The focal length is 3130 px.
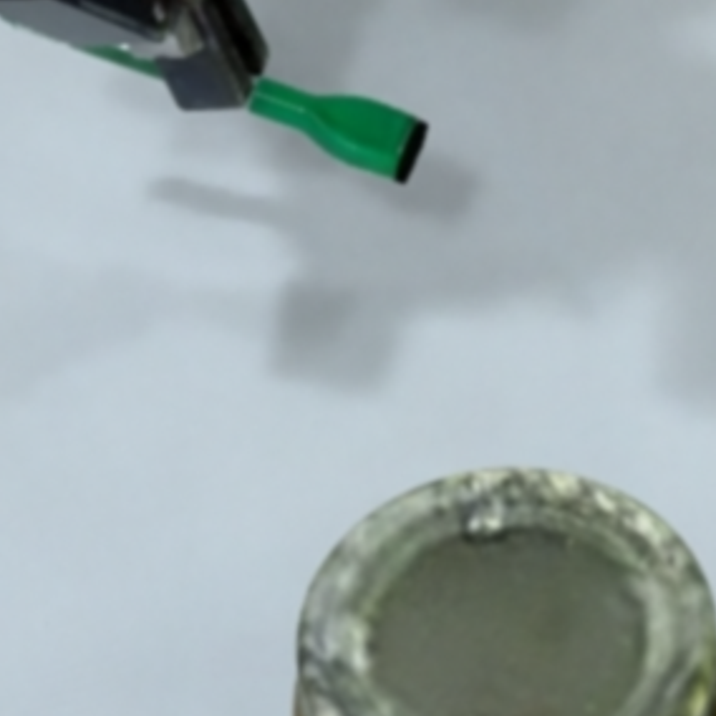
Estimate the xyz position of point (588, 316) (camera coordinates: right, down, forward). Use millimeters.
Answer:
(65, -12, 875)

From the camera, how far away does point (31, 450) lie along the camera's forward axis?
0.861 metres

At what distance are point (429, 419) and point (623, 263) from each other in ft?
0.255

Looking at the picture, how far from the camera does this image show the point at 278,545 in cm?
83.1

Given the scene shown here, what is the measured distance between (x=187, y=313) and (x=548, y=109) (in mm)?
129

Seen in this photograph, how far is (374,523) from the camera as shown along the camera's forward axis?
63.0cm

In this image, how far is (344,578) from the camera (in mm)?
624

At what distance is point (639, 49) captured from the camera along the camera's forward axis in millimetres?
945

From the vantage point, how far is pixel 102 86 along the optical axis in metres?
0.955

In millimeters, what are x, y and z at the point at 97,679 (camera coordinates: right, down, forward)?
(-67, 83, 808)

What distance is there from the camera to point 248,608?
81.8 centimetres

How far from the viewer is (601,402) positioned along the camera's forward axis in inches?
33.61

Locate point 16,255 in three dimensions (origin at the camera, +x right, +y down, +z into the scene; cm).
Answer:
(-9.9, -3.0, 91.1)

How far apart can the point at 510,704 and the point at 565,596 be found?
2.8cm

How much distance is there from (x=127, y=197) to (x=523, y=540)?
0.323 m

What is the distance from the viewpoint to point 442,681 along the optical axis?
0.606 meters
